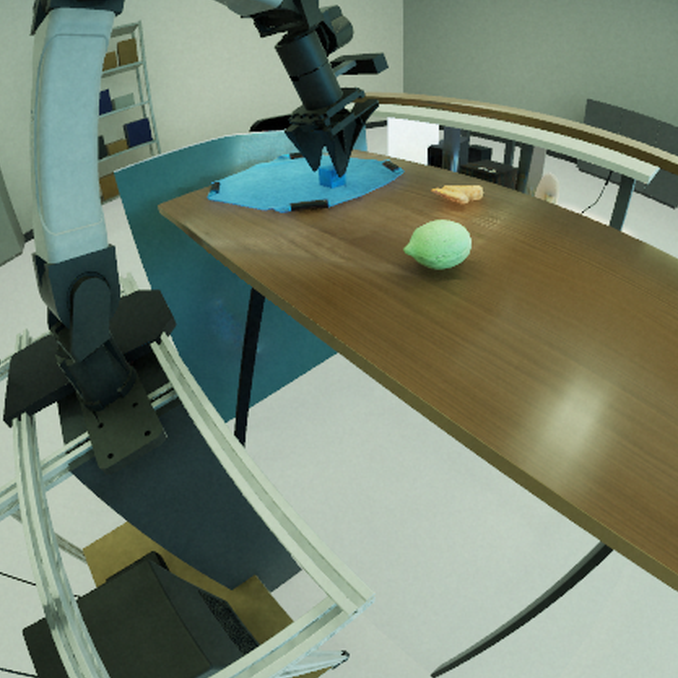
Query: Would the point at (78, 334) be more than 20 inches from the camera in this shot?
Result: no
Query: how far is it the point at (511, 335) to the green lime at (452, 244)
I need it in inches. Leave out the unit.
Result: 4
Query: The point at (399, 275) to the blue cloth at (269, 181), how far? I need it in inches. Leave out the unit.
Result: 14
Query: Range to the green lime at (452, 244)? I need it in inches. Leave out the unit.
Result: 11
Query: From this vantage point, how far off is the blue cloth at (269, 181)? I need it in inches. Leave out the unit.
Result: 22
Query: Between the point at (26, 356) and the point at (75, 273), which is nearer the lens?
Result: point at (75, 273)
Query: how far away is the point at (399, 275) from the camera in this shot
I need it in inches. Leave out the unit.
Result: 12
